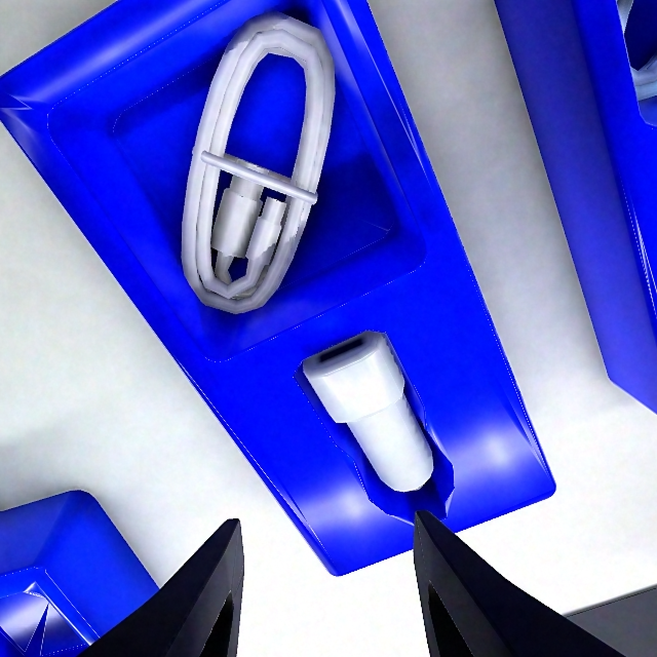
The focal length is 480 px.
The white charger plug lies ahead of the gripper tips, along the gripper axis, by 2.8 cm.
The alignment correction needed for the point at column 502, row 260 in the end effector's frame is 5.5 cm to the right and 5.2 cm up.
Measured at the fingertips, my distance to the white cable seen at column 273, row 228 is 7.7 cm.
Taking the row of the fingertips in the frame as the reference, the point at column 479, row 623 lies below it.
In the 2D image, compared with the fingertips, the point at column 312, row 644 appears lower.
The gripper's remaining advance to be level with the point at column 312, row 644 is 7.1 cm.
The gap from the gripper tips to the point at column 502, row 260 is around 9.4 cm.
